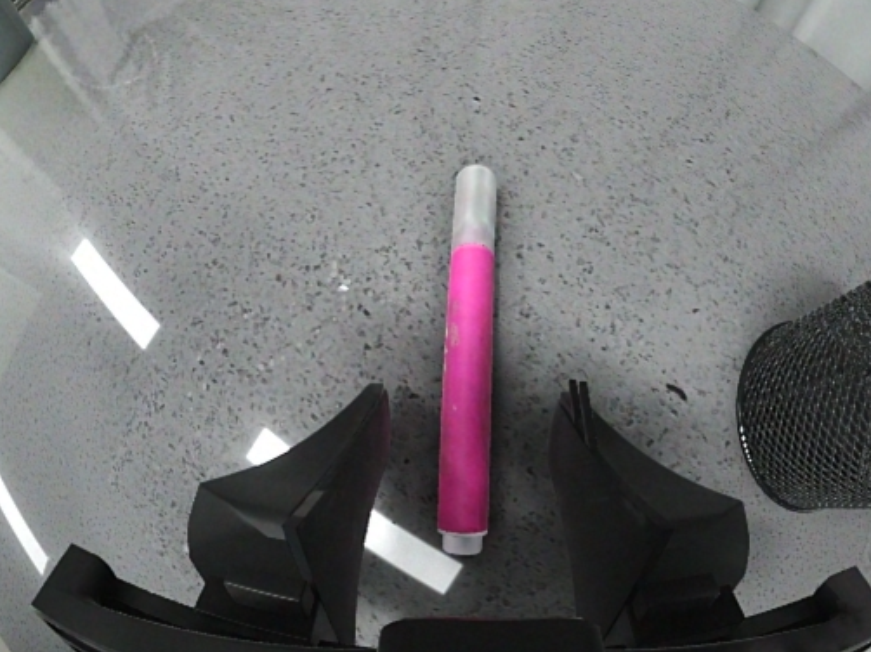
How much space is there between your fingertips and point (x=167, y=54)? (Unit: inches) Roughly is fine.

approx. 12 inches

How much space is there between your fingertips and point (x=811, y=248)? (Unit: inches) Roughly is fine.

approx. 7 inches

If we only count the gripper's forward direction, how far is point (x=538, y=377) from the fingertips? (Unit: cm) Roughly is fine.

approx. 2 centimetres

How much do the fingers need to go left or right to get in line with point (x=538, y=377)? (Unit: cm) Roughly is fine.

right 2 centimetres

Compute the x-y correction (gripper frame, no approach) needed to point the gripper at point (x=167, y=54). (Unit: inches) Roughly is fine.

left 8 inches, then up 6 inches

